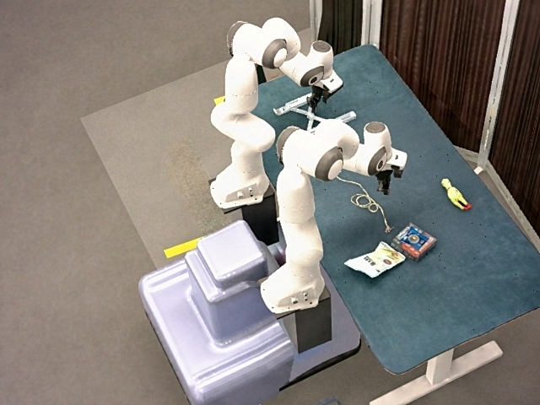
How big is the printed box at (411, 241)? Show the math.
Actual span ≈ 12.2 cm
Edge pixels: (399, 232), (427, 252)
Apparent span = √((427 − 399)² + (252 − 232)²) = 34 px
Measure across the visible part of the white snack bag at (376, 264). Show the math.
Actual span ≈ 8.0 cm
Edge pixels: (370, 253), (381, 272)
Apparent span = √((381 − 370)² + (272 − 253)²) = 22 px
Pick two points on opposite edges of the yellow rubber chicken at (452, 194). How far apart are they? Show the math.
Actual span ≈ 14.3 cm
Edge pixels: (441, 182), (466, 209)
Apparent span = √((466 − 441)² + (209 − 182)²) = 37 px
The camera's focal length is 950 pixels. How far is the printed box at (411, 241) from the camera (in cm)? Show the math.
Depth = focal length × actual span ÷ apparent span = 950 × 12.2 ÷ 34 = 340.9 cm
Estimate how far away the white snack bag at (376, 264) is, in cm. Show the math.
Depth = focal length × actual span ÷ apparent span = 950 × 8.0 ÷ 22 = 345.5 cm
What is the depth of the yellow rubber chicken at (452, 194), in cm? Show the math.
Depth = focal length × actual span ÷ apparent span = 950 × 14.3 ÷ 37 = 367.2 cm
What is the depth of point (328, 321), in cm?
347.5
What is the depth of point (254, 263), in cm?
340.1
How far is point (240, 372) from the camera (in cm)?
354.4
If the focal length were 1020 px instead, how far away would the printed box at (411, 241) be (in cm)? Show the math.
Depth = focal length × actual span ÷ apparent span = 1020 × 12.2 ÷ 34 = 366.0 cm
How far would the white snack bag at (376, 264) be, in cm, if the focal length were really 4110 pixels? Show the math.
Depth = focal length × actual span ÷ apparent span = 4110 × 8.0 ÷ 22 = 1494.5 cm
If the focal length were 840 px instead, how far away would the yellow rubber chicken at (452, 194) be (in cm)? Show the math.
Depth = focal length × actual span ÷ apparent span = 840 × 14.3 ÷ 37 = 324.6 cm
